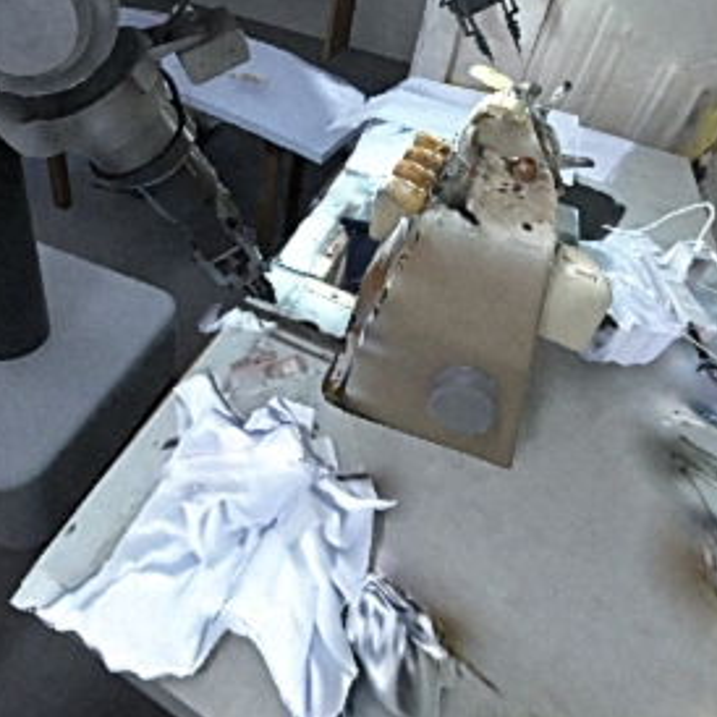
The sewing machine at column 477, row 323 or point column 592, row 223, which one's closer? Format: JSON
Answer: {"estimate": "sewing machine at column 477, row 323"}
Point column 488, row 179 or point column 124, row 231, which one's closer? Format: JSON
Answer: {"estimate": "point column 488, row 179"}
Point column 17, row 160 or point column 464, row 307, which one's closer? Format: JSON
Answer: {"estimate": "point column 464, row 307"}
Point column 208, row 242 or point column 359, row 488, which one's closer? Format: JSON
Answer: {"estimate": "point column 208, row 242"}
